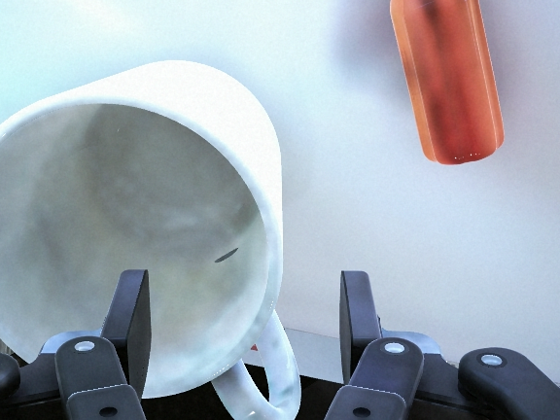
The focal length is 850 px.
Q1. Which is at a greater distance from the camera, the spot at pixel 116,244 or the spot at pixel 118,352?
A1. The spot at pixel 116,244.

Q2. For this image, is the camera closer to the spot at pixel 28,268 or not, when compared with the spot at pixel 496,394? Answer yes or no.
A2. No.

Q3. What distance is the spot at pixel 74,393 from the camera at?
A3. 0.149 m.

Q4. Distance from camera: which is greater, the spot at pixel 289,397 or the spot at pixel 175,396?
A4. The spot at pixel 175,396.

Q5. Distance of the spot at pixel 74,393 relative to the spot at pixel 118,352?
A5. 0.030 m.

